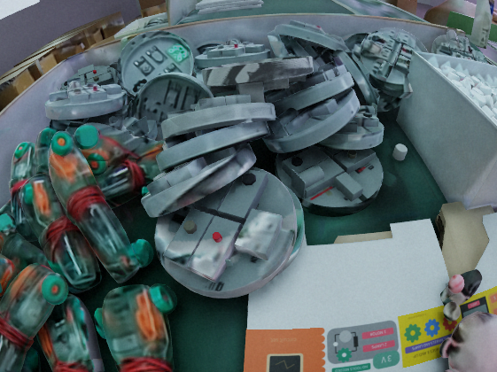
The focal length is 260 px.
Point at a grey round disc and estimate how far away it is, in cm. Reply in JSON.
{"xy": [230, 107], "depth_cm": 19.5}
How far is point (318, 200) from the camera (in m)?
0.235
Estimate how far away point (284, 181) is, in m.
0.254
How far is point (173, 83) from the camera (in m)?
0.296
